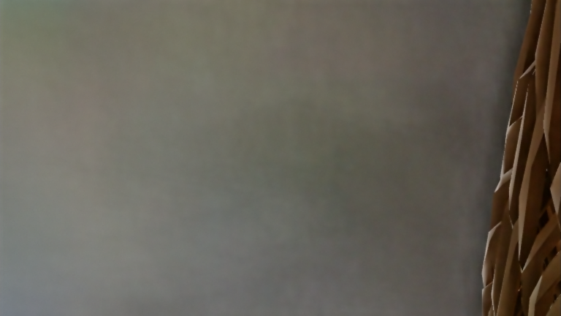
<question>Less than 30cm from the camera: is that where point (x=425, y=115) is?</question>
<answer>Yes.</answer>
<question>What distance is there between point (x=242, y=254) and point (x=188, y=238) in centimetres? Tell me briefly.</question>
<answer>About 1.2cm apart.</answer>
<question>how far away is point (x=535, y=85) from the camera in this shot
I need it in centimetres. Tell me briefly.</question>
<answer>About 10.1cm from the camera.</answer>
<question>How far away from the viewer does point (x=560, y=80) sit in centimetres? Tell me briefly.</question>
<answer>Its depth is about 9.1cm.</answer>
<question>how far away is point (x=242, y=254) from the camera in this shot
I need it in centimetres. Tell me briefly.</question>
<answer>About 13.4cm.</answer>
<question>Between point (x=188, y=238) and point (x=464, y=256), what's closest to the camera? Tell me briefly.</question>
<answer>Should be point (x=188, y=238).</answer>
